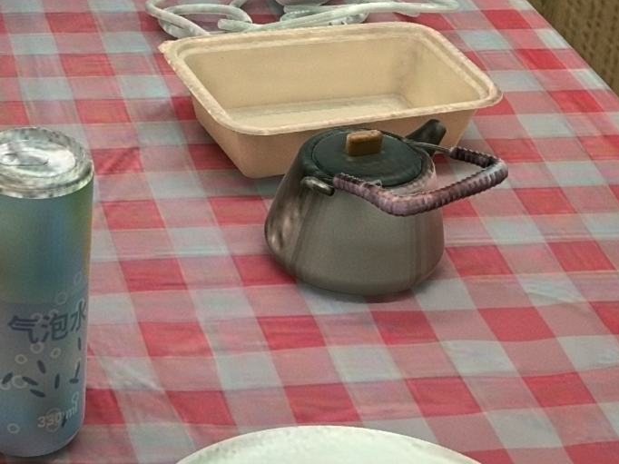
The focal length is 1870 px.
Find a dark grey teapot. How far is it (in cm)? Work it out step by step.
Pixel: (406, 238)
Edges: (296, 154), (443, 247)
Apparent span = √((443 − 296)² + (247 − 154)²) = 174 px
Physical span ≈ 9.6 cm
Depth = focal length × physical span / apparent span = 1870 × 9.6 / 174 = 103.2 cm
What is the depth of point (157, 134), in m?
1.146
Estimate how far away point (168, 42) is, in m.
1.151
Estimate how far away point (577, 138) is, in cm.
120.5
